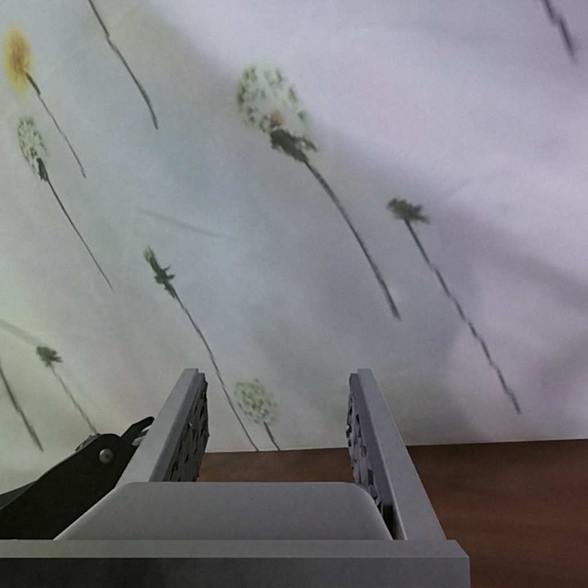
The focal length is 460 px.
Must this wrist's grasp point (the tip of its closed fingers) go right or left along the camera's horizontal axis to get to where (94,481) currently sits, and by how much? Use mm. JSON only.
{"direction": "left", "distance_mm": 134}

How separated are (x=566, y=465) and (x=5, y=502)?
52.6 centimetres

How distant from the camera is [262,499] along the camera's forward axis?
0.04 meters

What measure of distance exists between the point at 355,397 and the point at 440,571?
100mm

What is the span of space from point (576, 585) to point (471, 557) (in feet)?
0.22

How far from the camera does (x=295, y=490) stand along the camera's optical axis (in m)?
0.04

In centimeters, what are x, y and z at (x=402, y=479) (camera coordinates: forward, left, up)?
(9.0, -2.1, -3.6)

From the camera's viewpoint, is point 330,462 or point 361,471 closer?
point 361,471

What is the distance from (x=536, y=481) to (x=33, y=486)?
362 mm

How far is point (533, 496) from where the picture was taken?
0.34 m

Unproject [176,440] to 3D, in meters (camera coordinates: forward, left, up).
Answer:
(0.103, 0.026, -0.033)

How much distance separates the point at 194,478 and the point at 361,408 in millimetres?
47

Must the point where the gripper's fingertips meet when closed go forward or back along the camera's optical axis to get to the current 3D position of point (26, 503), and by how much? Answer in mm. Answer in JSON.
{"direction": "forward", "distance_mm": 160}

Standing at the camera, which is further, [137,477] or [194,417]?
[194,417]

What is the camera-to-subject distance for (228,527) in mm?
30

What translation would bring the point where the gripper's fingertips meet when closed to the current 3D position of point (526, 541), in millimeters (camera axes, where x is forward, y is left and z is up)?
(168, -159, -131)

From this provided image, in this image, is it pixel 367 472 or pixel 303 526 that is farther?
pixel 367 472

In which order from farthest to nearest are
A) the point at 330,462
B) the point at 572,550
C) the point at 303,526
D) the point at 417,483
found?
the point at 330,462
the point at 572,550
the point at 417,483
the point at 303,526

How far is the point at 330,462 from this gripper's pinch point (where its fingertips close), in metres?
0.42

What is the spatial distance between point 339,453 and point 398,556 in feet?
1.77

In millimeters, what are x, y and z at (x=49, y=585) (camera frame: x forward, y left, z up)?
(23, 12, -14)

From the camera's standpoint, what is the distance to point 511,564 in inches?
11.56

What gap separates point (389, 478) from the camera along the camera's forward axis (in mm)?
91

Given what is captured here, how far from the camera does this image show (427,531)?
78 millimetres

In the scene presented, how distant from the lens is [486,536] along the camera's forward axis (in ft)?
1.06

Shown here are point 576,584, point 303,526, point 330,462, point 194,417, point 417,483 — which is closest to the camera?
point 303,526

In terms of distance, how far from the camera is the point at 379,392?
121 millimetres
